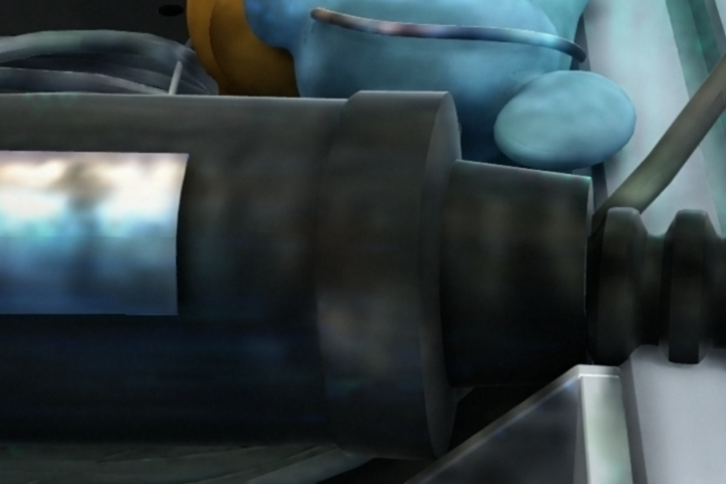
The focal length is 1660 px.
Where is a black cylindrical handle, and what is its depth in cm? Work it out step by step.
Position in the image: (176, 308)
Opposite edges: (322, 445), (327, 98)
Apparent size = √((327 − 322)² + (445 − 98)²) = 347 px
Actual size ≈ 4.2 cm
Depth = focal length × actual size ÷ apparent size = 1660 × 4.2 ÷ 347 = 20.1 cm
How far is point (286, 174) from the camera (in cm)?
19.4
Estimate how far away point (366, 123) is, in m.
0.199
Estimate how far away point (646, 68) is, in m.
0.255
